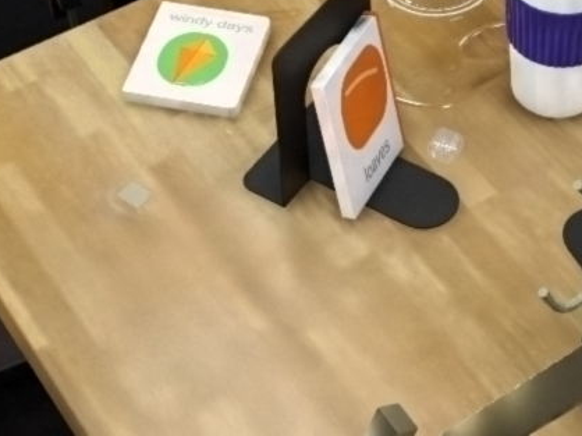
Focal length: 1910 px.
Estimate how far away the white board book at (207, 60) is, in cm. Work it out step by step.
Real size ≈ 9.3 cm
Opposite edges: (140, 49), (255, 68)
Size in the image = √((255 - 140)² + (68 - 49)²) = 117 px
Depth = focal length × real size / size in the image = 1910 × 9.3 / 117 = 151.8 cm
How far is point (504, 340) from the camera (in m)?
1.299
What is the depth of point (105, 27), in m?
1.532
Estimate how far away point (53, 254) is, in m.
1.365
